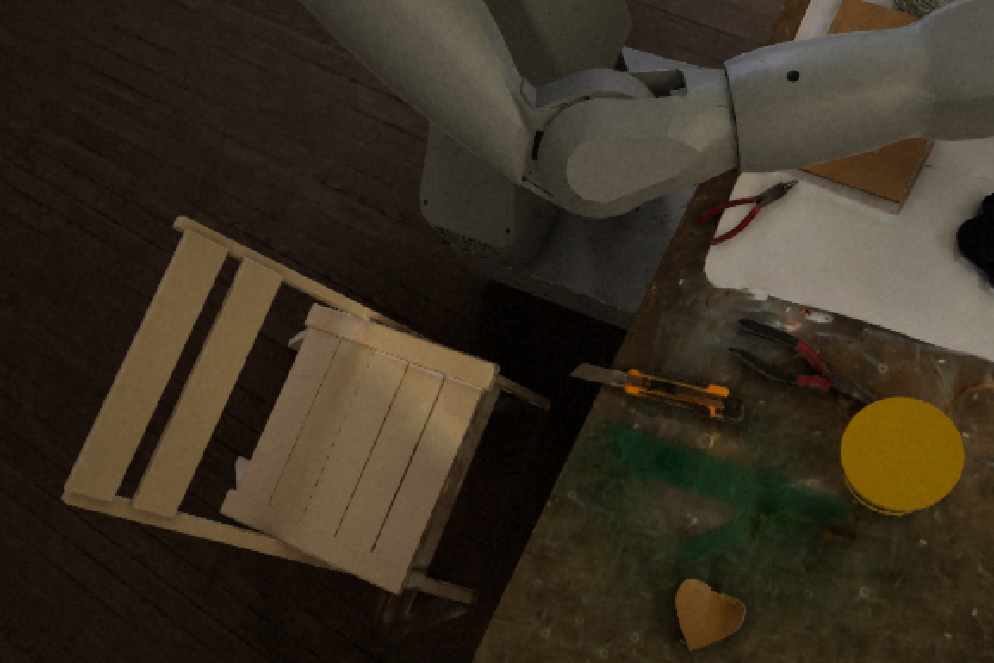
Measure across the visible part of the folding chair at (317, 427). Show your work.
Actual size ≈ 45.5 cm
Endpoints: (265, 554), (368, 308)
Size in pixels = √((368 - 265)² + (554 - 308)²) = 267 px
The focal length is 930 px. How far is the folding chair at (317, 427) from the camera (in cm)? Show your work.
Distance = focal length · actual size / size in pixels = 930 · 45.5 / 267 = 158.5 cm
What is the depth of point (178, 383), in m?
2.26
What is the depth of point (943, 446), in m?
0.93
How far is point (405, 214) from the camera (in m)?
2.19
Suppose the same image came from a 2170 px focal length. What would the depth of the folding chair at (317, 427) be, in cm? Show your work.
Distance = focal length · actual size / size in pixels = 2170 · 45.5 / 267 = 369.8 cm
